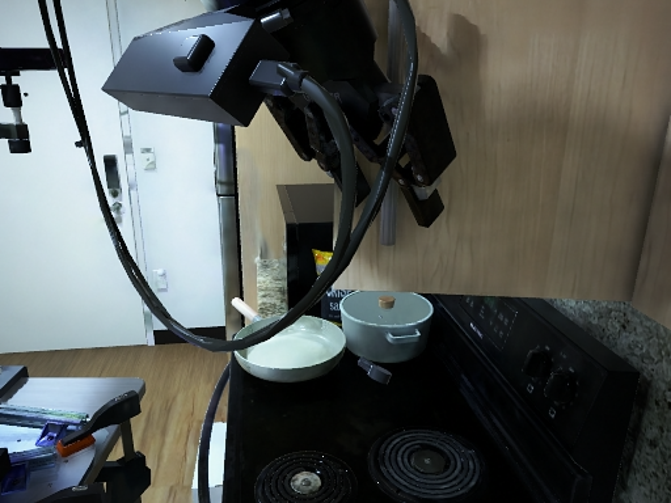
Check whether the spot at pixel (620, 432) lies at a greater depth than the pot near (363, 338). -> No
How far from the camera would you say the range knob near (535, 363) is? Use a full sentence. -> Relative to the camera, the range knob near (535, 363) sits at a depth of 91 centimetres.
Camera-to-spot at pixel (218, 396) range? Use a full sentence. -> The camera depth at the spot at pixel (218, 396) is 131 centimetres.
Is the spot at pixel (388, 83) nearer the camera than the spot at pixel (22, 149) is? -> Yes
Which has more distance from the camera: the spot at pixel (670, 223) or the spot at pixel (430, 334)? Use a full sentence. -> Comparing the spot at pixel (430, 334) with the spot at pixel (670, 223), the object at greater depth is the spot at pixel (430, 334).
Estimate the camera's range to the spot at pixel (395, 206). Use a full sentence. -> The camera depth at the spot at pixel (395, 206) is 39 centimetres.
